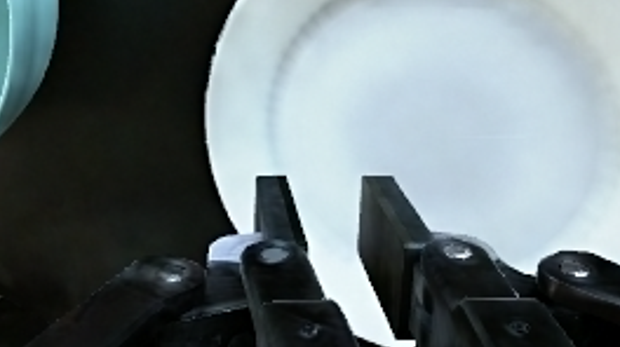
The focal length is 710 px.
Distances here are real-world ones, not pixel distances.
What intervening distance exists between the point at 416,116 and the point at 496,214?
1.97 inches

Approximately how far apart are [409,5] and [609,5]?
2.64 inches

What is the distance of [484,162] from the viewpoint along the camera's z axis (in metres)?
0.29

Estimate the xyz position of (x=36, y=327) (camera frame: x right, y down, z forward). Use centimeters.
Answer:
(-22.0, 12.4, 55.5)

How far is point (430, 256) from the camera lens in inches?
5.16

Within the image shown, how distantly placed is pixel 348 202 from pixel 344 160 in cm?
1.9

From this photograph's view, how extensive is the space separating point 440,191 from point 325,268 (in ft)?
0.20

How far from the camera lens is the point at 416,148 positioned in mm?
296

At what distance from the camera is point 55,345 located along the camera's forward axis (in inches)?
3.88

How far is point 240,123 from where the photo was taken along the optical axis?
0.31m

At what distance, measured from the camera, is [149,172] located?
342 mm

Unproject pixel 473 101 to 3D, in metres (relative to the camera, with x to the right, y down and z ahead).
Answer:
(0.062, -0.028, 0.283)

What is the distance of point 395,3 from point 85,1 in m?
0.15

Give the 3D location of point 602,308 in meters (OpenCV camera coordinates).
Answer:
(0.046, 0.021, 0.124)

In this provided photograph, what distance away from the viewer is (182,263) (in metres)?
0.12

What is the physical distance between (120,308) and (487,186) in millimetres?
210

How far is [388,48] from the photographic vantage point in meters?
0.28

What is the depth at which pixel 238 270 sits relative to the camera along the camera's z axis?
133 mm
